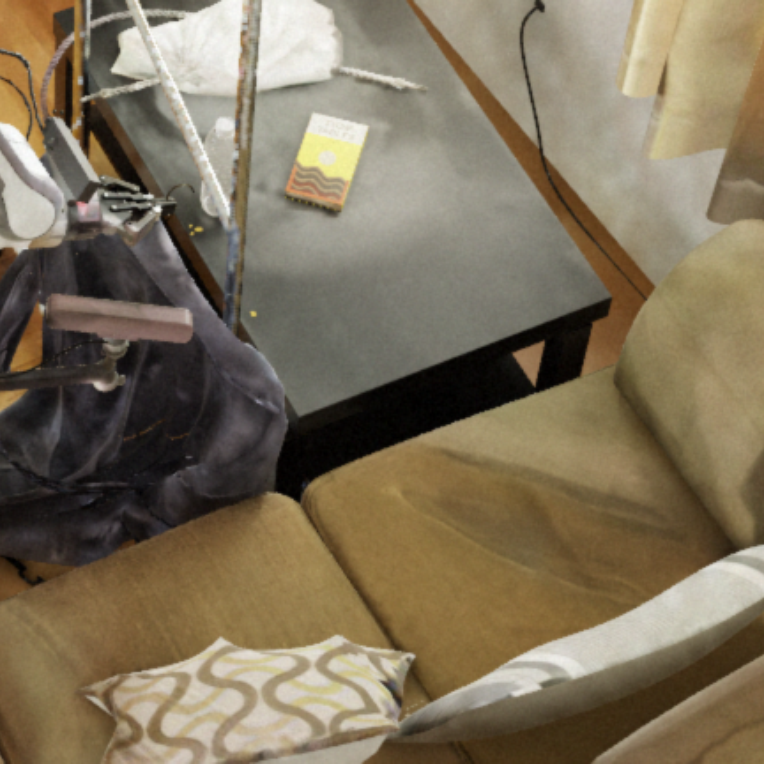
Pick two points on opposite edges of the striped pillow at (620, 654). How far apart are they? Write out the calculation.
Physical size ≈ 10.9 cm
Edge pixels: (605, 622), (637, 691)
Size in the image = √((637 − 605)² + (691 − 622)²) = 76 px
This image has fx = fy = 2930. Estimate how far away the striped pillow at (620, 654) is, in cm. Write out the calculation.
Distance from the camera = focal length × physical size / size in the image = 2930 × 10.9 / 76 = 420.2 cm
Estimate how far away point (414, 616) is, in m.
4.233
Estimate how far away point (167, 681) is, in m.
3.964
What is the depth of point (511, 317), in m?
4.577
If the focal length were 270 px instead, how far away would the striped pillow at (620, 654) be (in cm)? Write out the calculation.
Distance from the camera = focal length × physical size / size in the image = 270 × 10.9 / 76 = 38.7 cm
